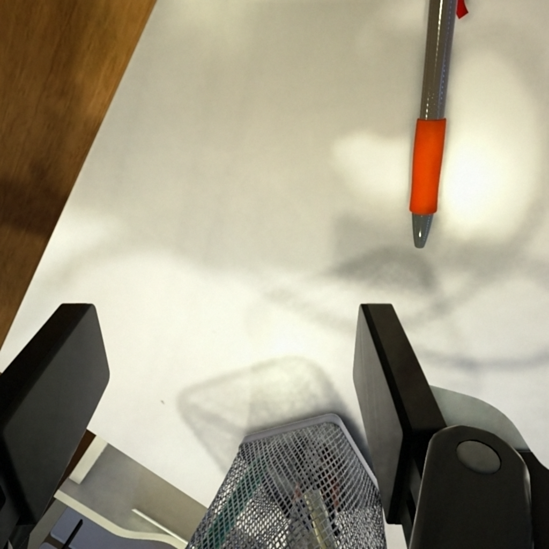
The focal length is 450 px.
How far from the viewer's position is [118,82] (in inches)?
37.41

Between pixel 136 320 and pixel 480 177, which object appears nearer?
pixel 480 177

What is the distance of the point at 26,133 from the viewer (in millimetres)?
1048

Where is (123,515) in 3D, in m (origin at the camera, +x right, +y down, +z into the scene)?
(-0.156, 0.249, 0.465)

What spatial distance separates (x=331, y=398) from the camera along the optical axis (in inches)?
10.18

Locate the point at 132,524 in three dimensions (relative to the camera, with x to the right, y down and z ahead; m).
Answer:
(-0.146, 0.257, 0.464)

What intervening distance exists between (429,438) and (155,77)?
19.2cm

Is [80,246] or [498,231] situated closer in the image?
[498,231]

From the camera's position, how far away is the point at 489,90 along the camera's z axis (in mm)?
176

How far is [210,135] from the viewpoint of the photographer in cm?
20.8

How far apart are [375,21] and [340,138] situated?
45 millimetres

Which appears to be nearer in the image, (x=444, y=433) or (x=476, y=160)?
(x=444, y=433)

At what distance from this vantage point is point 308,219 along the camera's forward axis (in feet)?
0.706

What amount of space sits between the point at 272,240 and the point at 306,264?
20 mm

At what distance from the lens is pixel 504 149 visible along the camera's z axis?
184mm

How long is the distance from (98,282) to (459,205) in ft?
0.639

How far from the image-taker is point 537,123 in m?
0.178
